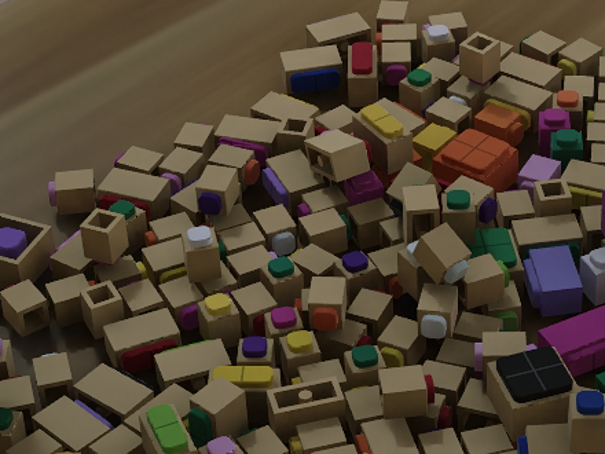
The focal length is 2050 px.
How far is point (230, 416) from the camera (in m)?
0.446
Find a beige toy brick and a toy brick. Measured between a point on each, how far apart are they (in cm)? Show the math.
Beige toy brick: pixel (223, 322), depth ≈ 47.6 cm
Toy brick: pixel (362, 85), depth ≈ 55.2 cm
Offset in the image plane ≈ 6.7 cm
Depth offset = 55.2 - 47.6 = 7.6 cm
Total distance = √(offset in the image plane² + depth offset²) = √(6.7² + 7.6²) = 10.1 cm
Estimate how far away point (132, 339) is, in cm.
47.4
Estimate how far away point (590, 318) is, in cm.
47.3
